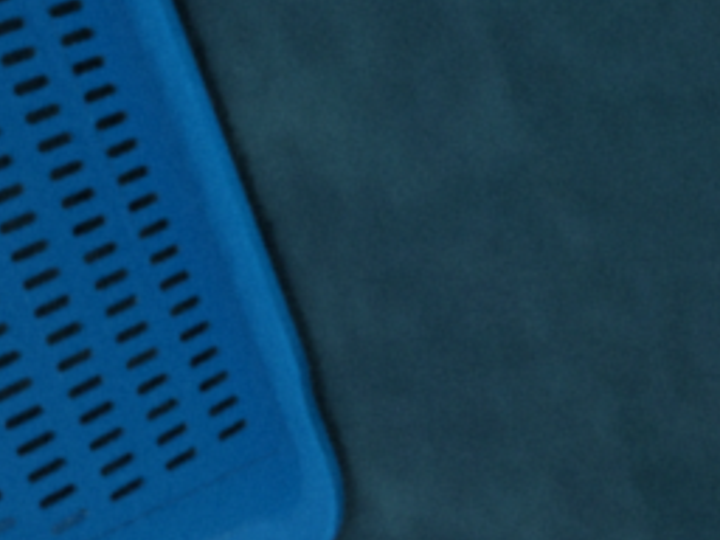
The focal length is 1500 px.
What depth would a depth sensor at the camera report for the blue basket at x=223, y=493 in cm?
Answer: 41.4 cm
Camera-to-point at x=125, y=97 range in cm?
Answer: 39.6 cm
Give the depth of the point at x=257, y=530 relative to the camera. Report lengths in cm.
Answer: 45.3 cm
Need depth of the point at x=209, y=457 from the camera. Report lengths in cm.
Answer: 40.9 cm
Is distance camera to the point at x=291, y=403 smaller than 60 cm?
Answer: Yes
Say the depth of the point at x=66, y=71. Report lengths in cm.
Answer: 38.6 cm
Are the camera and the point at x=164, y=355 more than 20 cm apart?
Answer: Yes
